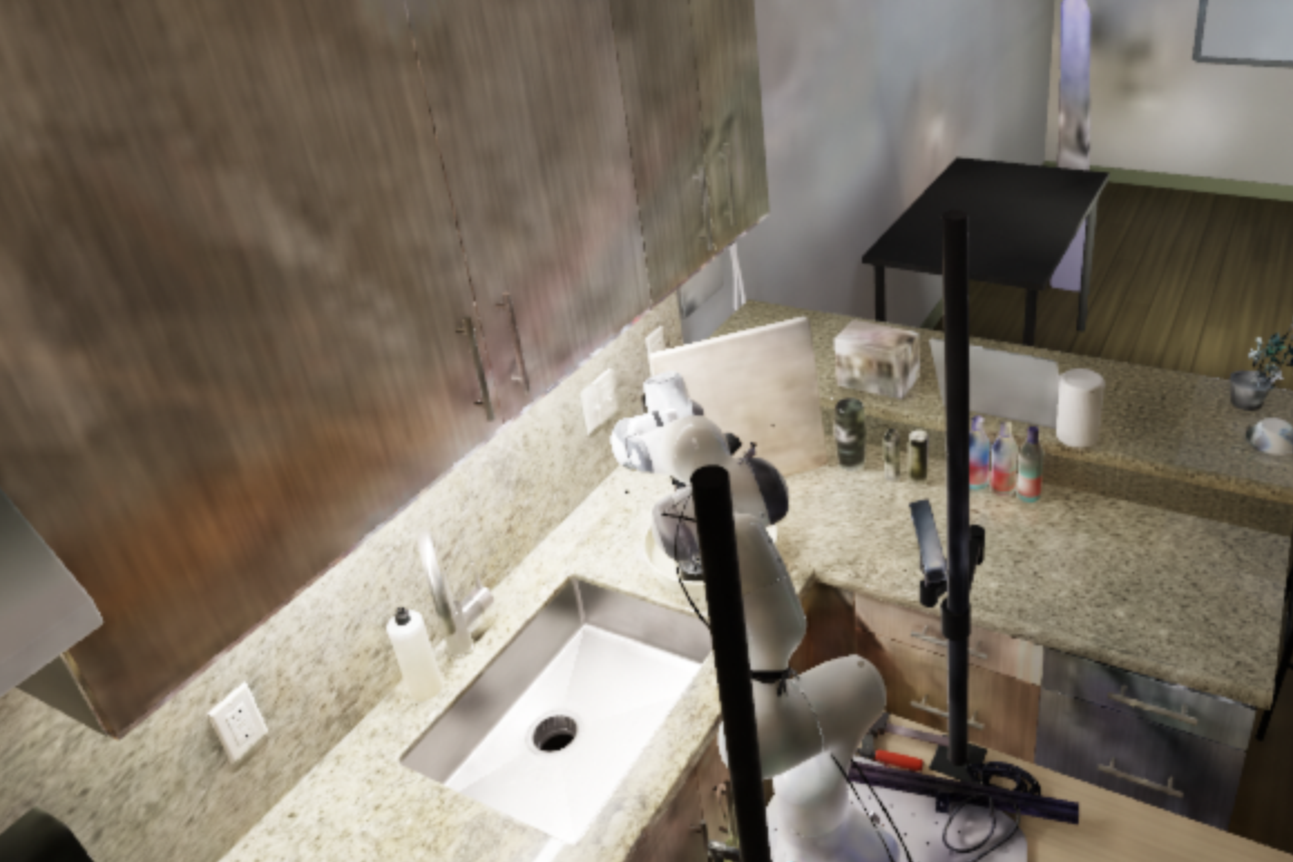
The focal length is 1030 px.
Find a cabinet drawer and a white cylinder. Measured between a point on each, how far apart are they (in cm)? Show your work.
Cabinet drawer: at (898, 619), depth ≈ 215.6 cm
White cylinder: at (1086, 416), depth ≈ 223.0 cm
Difference in the image plane ≈ 59.1 cm
Depth difference = 223.0 − 215.6 = 7.4 cm
Straight-line distance = √(difference in the image plane² + depth difference²) = √(59.1² + 7.4²) = 59.6 cm
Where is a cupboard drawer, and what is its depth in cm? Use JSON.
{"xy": [1142, 693], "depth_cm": 194.8}
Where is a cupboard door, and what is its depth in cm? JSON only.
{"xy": [481, 45], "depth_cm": 146.7}
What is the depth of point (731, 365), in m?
2.318
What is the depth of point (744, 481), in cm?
156.3
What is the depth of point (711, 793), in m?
1.957
